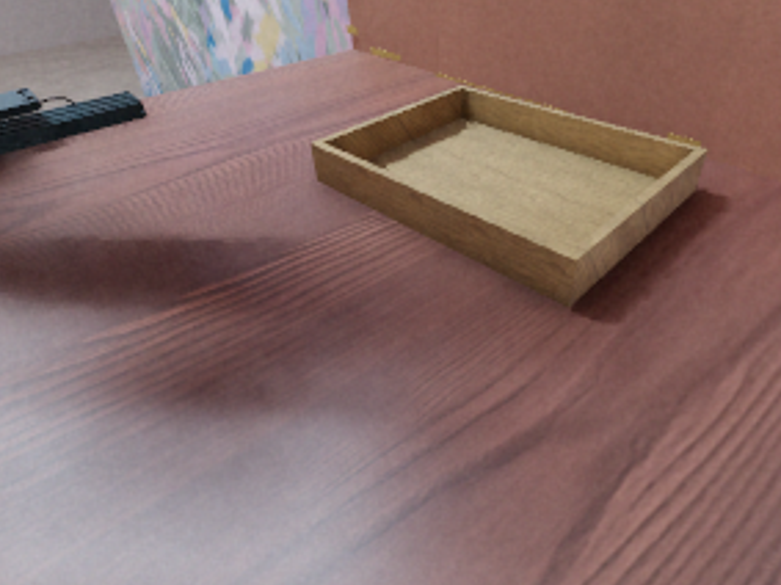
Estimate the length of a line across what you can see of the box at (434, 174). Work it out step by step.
True span ≈ 29.7 cm
Edge pixels: (312, 142), (650, 231)
Span in pixels = √((650 - 312)² + (231 - 142)²) = 350 px
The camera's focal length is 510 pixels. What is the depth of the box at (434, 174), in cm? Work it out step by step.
Distance = focal length × true span / span in pixels = 510 × 29.7 / 350 = 43.3 cm
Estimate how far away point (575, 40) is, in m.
0.565
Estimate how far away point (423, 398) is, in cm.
28.3
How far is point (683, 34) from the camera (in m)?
0.479
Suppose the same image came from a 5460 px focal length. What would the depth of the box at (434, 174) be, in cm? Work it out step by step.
Distance = focal length × true span / span in pixels = 5460 × 29.7 / 350 = 463.3 cm
